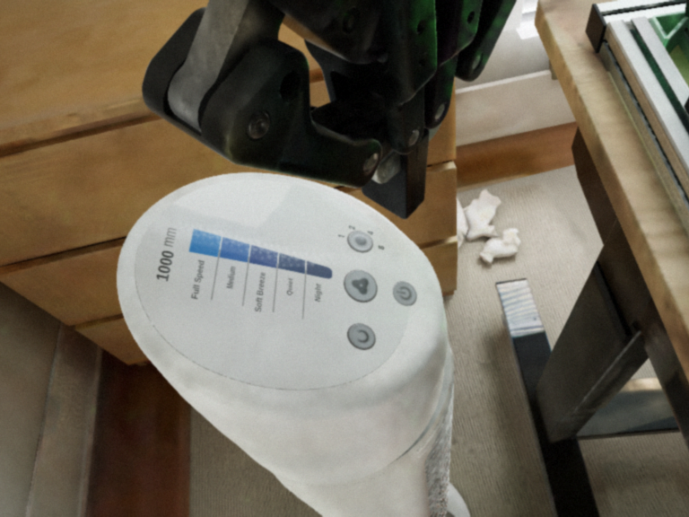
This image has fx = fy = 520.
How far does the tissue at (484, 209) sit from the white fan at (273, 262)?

Best guess: 47.5 inches.

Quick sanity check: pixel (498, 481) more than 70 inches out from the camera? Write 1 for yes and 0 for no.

0

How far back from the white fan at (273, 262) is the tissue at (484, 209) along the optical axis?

Approximately 44.6 inches.

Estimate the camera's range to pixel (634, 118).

Roughly 19.5 inches.

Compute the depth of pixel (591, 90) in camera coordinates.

About 20.7 inches from the camera.

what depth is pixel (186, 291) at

Looks like 8.0 inches.

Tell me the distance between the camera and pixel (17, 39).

It's 29.1 inches away.

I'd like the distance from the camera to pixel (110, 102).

The depth is 24.9 inches.

